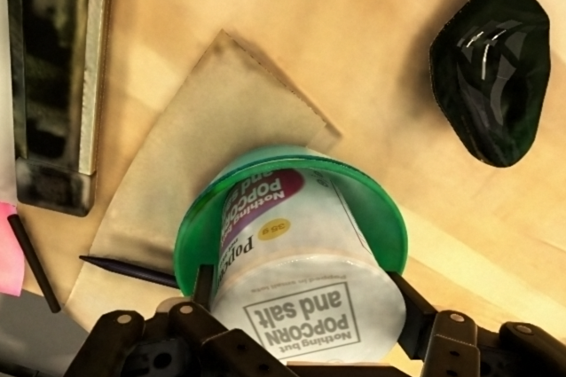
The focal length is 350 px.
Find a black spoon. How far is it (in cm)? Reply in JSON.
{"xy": [505, 44], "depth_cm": 16.9}
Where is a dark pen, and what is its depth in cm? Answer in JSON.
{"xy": [101, 262], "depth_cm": 23.4}
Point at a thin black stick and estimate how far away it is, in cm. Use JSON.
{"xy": [21, 237], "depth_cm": 22.3}
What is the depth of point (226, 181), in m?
0.148
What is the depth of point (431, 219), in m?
0.231
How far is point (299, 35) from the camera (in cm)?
17.0
